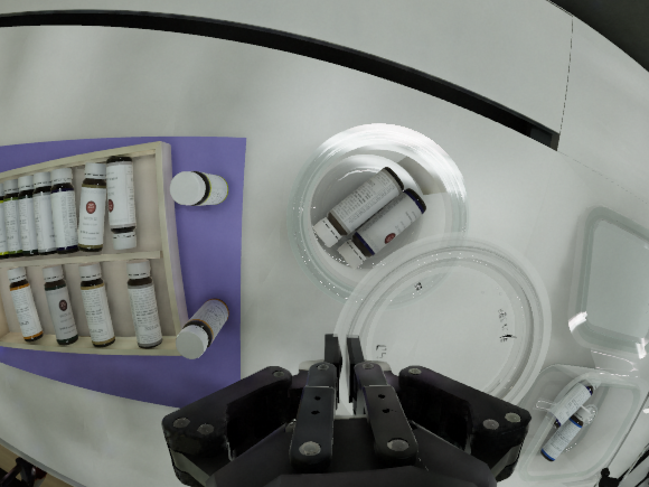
What's the distance to point column 577, row 116 from the camera position?
1: 296 millimeters
2: 485 millimeters
3: 795 millimeters
4: 180 millimeters
1: 296 millimeters
From the viewpoint of this shot, is point column 62, row 228 under 100 millimeters away?
1: No
2: Yes
1: No
how far away is the blue banded white vial @ column 386, row 227 from the camera in this shot
1: 140 millimeters
2: 278 millimeters
2: 278 millimeters
Give me the range from the camera to point column 68, row 392.
1: 570 millimeters
2: 314 millimeters
2: 314 millimeters
Report the depth value at point column 473, row 86.
1: 134 millimeters
2: 624 millimeters
3: 289 millimeters
3: 289 millimeters
Depth reading at point column 486, row 43?
1: 540 millimeters
2: 78 millimeters
3: 148 millimeters
4: 283 millimeters
4: 283 millimeters
Let me know the depth of point column 289, row 151.
1: 422 millimeters
2: 292 millimeters
3: 202 millimeters
4: 139 millimeters
2: 292 millimeters
